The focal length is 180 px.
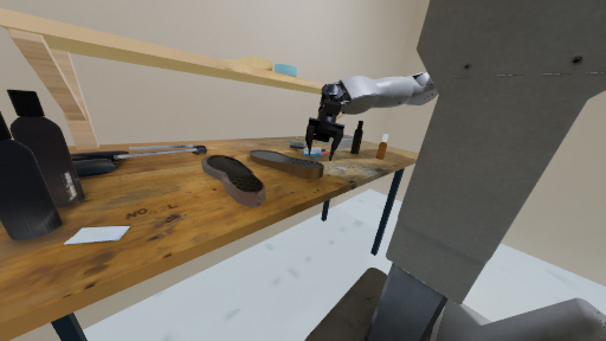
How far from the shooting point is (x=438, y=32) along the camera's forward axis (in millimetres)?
303

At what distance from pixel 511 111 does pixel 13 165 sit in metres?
0.62

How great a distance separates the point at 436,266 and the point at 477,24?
1.437 ft

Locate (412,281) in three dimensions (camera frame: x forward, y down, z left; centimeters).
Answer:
(43.4, 27.1, -26.8)

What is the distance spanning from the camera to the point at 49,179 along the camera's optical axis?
9.77 inches

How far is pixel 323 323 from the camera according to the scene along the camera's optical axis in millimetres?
605

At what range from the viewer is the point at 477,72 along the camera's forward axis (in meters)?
0.28

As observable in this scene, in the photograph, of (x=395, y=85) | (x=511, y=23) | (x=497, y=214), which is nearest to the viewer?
(x=511, y=23)

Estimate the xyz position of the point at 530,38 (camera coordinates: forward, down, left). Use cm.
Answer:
(23.7, -17.7, -30.6)

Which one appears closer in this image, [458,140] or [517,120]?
[517,120]

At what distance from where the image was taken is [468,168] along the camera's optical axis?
0.997 feet

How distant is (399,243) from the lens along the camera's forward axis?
1.379ft

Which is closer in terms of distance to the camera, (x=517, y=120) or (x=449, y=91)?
(x=517, y=120)

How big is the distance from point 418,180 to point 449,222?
9.1cm

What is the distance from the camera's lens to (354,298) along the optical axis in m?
0.70

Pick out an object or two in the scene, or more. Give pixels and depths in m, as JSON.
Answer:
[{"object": "light blue cylinder", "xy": [287, 69], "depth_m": 0.546}, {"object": "black shoe tree", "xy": [84, 166], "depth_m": 0.361}, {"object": "white paper note", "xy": [100, 233], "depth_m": 0.225}, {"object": "shoe sole", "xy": [229, 167], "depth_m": 0.449}]

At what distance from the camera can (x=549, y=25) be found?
0.23 m

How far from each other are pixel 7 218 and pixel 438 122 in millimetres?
601
